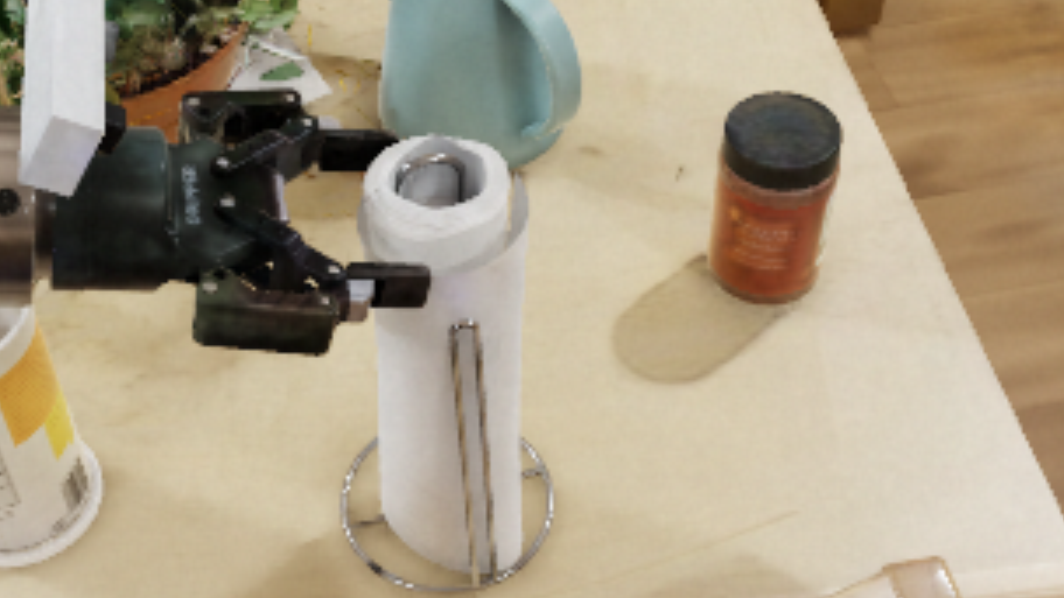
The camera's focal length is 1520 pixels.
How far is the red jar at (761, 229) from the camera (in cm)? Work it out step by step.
True span ≈ 7.2 cm
Edge pixels: (710, 222), (825, 239)
Apparent span = √((825 − 710)² + (239 − 222)²) = 116 px
Depth = focal length × true span ÷ apparent span = 1520 × 7.2 ÷ 116 = 94.3 cm
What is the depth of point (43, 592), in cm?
88.0
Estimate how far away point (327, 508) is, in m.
0.909
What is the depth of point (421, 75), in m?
1.072
